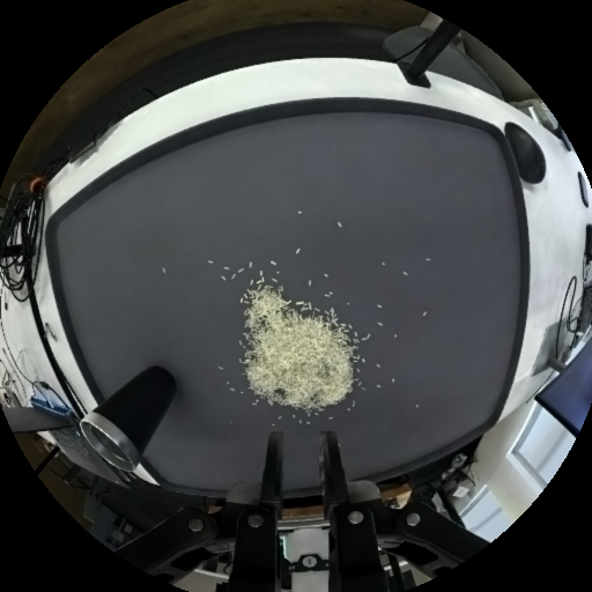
Question: In the actual world, the black tumbler at pixel (125, 439) is how far from the point at (285, 482)? Say it as you would aloud.
Answer: Three hundred twenty-four millimetres.

Question: Depth estimate for the dark grey tray at pixel (204, 209), please. Say it as you would aloud.
Answer: Two hundred twelve millimetres.

Question: Based on this photo, what's the distance between the point at (349, 76) and the dark grey tray at pixel (204, 209)? Say it as you would aloud.
Answer: Two hundred sixty-six millimetres.

Question: If I'm looking through this camera, how far away is the point at (429, 167)? Say it as you would aloud.
Answer: Two hundred three millimetres.

Question: I'd like to know the distance between the point at (78, 254) and the point at (412, 246). Say it as you would aloud.
Answer: Four hundred seventy-nine millimetres.

Question: Who's closer to the camera, the point at (297, 140) or the black tumbler at pixel (125, 439)?
Answer: The black tumbler at pixel (125, 439).

Question: Report the point-to-point distance between the point at (309, 520) and the point at (429, 167). Say it as you would aloud.
Answer: Eight hundred five millimetres.

Question: Estimate how far from the lens the point at (412, 246) is. Say it as you would aloud.
Answer: Two hundred twenty-five millimetres.

